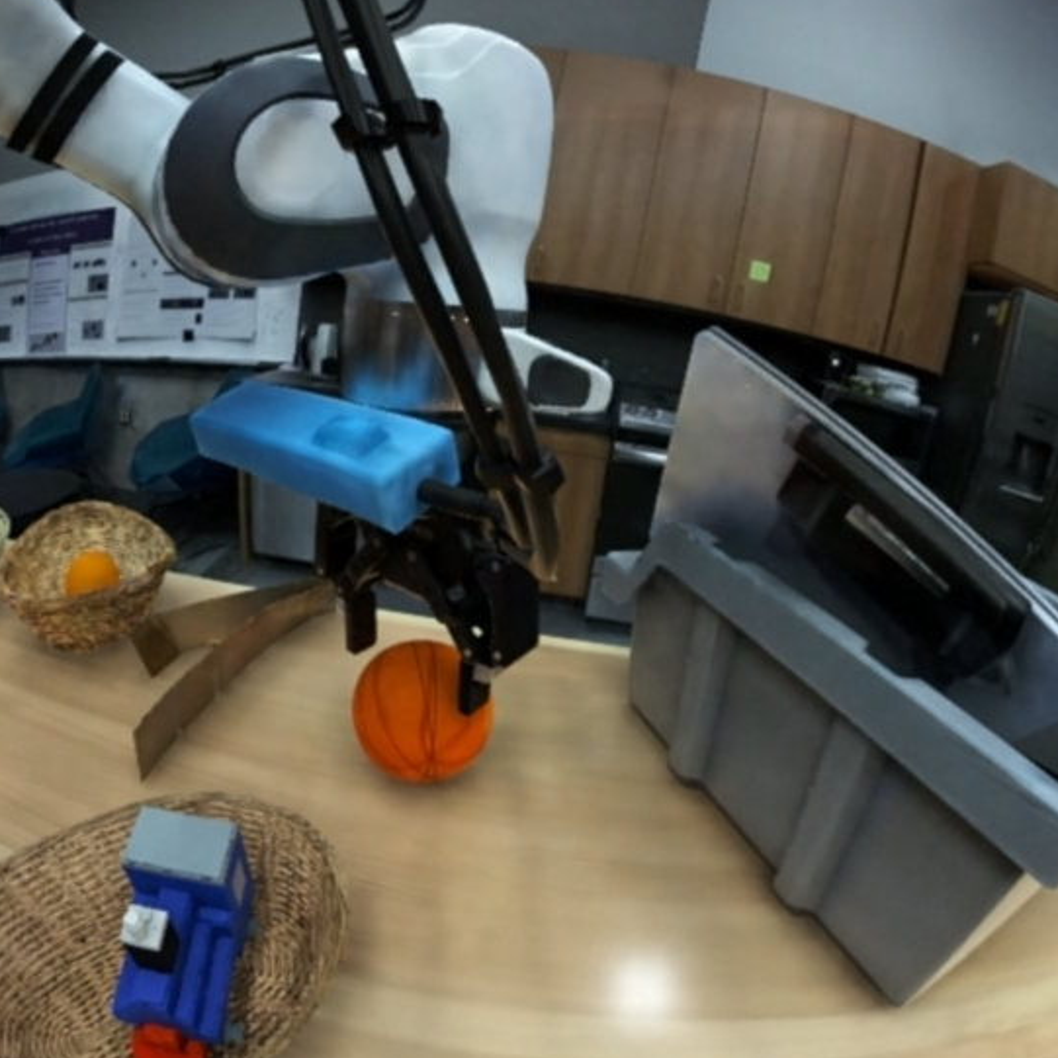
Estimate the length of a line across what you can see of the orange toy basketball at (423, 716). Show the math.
Actual size ≈ 8.5 cm
Edge pixels: (375, 655), (464, 768)
Size in the image = √((464 − 375)² + (768 − 655)²) = 144 px
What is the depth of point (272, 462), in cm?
21.6
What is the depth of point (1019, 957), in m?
0.295
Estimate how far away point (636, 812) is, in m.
0.387
